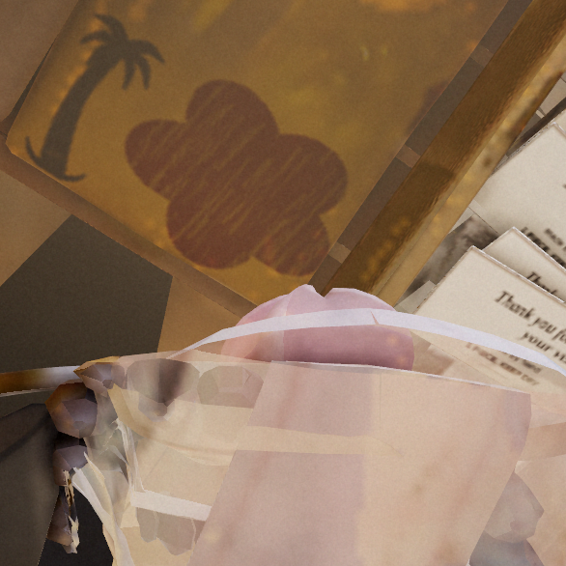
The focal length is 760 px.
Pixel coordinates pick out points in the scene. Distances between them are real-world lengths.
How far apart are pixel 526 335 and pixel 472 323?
0.016 m

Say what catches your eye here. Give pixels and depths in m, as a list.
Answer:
- open rectangular box (530,56): 0.207 m

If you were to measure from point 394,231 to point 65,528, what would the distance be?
5.67 inches

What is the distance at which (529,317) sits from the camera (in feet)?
0.696

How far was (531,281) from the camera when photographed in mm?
212

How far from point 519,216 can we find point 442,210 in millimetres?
24

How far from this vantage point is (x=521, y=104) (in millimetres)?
196

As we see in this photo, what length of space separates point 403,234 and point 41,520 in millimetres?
142

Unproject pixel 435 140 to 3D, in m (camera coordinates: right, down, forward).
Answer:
(0.049, -0.046, 0.241)

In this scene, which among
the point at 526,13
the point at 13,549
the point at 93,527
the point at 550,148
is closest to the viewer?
the point at 13,549

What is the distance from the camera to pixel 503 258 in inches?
8.21

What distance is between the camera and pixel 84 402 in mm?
99

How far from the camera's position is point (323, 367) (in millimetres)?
93

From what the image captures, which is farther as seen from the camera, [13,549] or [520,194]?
[520,194]

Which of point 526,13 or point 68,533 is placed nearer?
point 68,533

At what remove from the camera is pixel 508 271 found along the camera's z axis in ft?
0.673

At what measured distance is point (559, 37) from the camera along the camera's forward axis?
0.197 metres

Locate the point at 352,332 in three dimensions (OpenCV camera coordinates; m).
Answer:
(0.010, 0.007, 0.107)
